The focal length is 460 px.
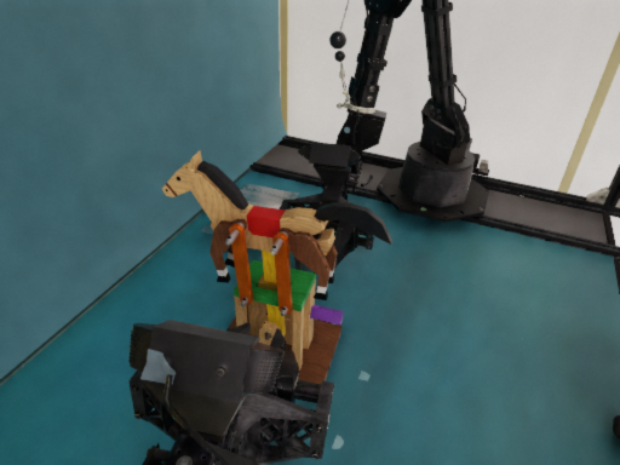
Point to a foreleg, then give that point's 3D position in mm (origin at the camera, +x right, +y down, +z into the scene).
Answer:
(217, 245), at (-99, 14, 497)

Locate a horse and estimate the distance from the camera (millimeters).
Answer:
(230,208), 473 millimeters

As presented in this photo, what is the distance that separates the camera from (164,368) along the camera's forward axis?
0.253 m

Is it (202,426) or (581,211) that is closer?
(202,426)

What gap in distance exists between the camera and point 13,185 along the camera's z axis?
529mm

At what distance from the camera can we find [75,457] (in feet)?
1.586

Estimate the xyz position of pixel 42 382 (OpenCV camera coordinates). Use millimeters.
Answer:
(-320, 179, 557)

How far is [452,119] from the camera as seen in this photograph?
0.781 meters

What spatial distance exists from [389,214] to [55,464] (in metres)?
0.640

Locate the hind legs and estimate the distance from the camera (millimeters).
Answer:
(309, 254), 467 millimeters

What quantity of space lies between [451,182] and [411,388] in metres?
0.405

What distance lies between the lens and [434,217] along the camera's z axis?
32.63 inches

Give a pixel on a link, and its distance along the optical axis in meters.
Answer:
(283,292), 0.491 meters

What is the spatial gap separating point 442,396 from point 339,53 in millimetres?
489

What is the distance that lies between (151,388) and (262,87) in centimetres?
85.2

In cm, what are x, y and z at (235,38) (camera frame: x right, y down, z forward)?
(-13.9, -36.3, 86.7)

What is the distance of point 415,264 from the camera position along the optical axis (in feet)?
2.503

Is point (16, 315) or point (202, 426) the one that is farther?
point (16, 315)

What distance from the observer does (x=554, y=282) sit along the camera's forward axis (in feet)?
2.416

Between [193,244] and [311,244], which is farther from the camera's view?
[193,244]

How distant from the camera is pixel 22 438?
49.8cm
